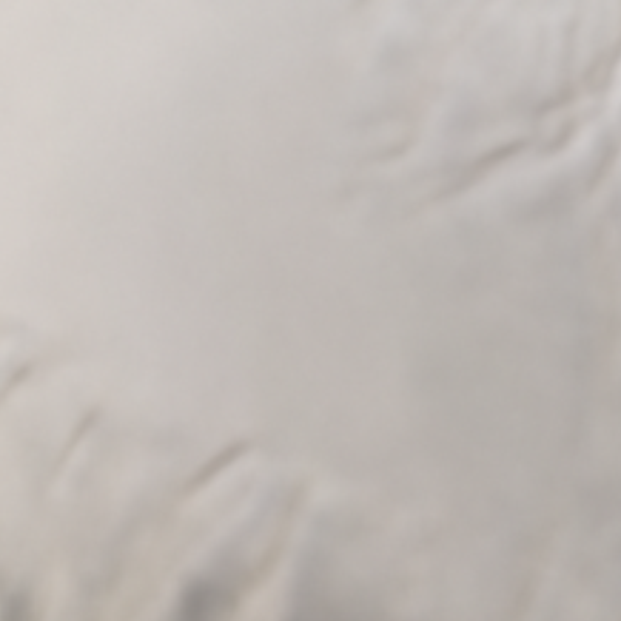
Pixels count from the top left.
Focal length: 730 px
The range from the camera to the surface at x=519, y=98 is 0.117m.
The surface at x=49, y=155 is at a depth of 0.130m.
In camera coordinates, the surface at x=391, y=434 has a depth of 0.106m.
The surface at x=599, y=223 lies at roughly 0.109m from the camera.
